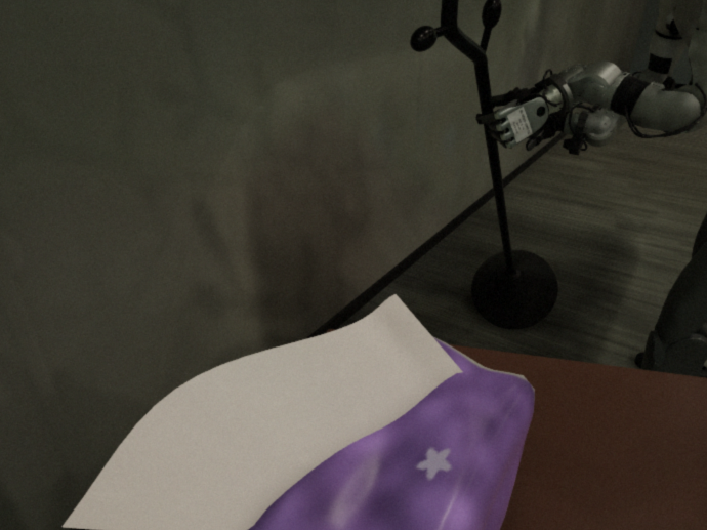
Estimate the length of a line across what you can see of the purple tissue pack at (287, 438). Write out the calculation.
True size ~ 14.5 cm
Edge pixels: (125, 438), (525, 438)
Size in pixels = 525 - 125 = 400 px
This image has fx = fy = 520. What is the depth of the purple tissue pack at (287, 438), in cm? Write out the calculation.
Depth = focal length * true size / size in pixels = 520 * 14.5 / 400 = 18.9 cm
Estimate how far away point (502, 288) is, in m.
1.603
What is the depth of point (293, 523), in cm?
16.3
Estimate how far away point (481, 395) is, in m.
0.218
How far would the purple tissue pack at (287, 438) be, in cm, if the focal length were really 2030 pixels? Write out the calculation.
Depth = focal length * true size / size in pixels = 2030 * 14.5 / 400 = 73.6 cm
